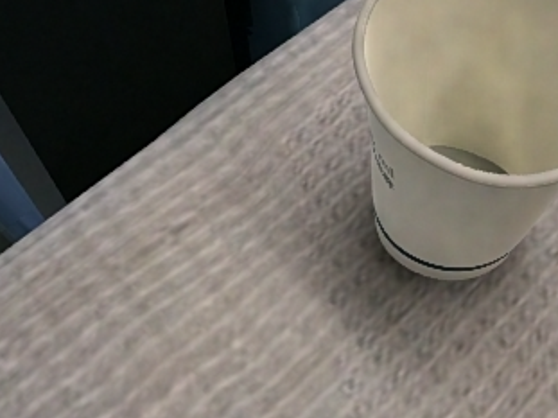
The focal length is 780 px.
> Which is farther from the spot the photo was taken from, the spot at pixel 506,178 or the spot at pixel 399,99? Tell me briefly.
It would be the spot at pixel 399,99.
> What's the distance from my viewpoint to the spot at pixel 200,40? Tell me briefly.
It's roughly 48 centimetres from the lens.
> What's the depth to the white paper cup located at 492,42? Tell me briefly.
23 centimetres, roughly.
> how far apart the white paper cup located at 492,42 and the spot at pixel 8,8
Tell me briefly.
Estimated: 24 centimetres.
> So is the spot at pixel 106,83 further from the camera than 20 centimetres, would you say? Return a boolean.
true
